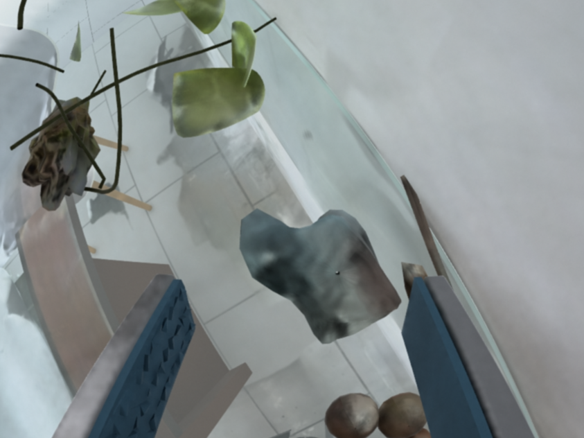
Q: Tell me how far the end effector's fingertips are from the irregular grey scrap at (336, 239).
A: 53 millimeters.
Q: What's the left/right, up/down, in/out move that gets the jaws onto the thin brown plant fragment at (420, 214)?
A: Right: 52 millimeters, then up: 1 millimeter, then forward: 59 millimeters.
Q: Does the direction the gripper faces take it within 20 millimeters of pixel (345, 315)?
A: No.
